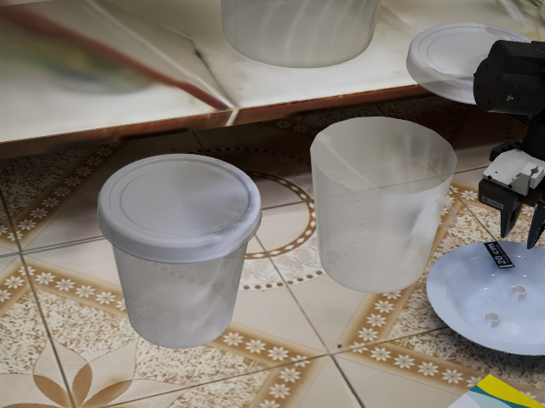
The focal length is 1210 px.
**If you measured straight from pixel (496, 344) to pixel (503, 178) with a ruler, what would you get (meters)?**
approximately 0.18 meters

**i need the depth for pixel (499, 182)
In meters, please.**
approximately 1.25 meters

**Could you estimate how far pixel (496, 344) is from the camera (meters)?**
approximately 1.27 meters

**Quick one: depth of pixel (490, 245) (meters)?**
approximately 1.42 meters

